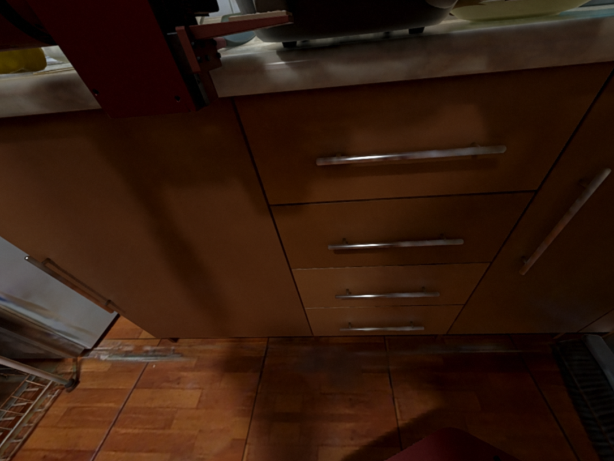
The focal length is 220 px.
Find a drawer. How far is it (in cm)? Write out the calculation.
Position in the image: (325, 237)
Opposite edges: (281, 238), (513, 225)
Size in the image = sqrt((513 - 281)**2 + (238 - 225)**2) = 232 px
Physical size ~ 44.4 cm
Distance = focal length * physical size / size in the image = 220 * 44.4 / 232 = 42.1 cm
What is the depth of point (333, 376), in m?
0.763
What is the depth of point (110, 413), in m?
0.738
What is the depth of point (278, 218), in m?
0.409
